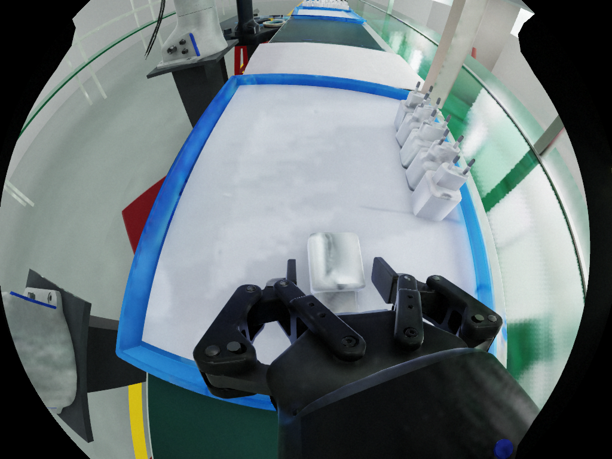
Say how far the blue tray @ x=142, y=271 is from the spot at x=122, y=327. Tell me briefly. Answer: 5.8cm or so.
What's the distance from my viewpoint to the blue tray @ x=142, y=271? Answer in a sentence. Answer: It's roughly 16.1cm from the lens.
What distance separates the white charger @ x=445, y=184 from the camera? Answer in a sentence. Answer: It's 16.4cm away.
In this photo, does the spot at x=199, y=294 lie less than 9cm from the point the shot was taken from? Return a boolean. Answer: false
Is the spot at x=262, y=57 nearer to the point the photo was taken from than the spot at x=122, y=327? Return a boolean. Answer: false
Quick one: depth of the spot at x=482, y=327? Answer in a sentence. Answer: The camera is 6.8cm from the spot at x=482, y=327.
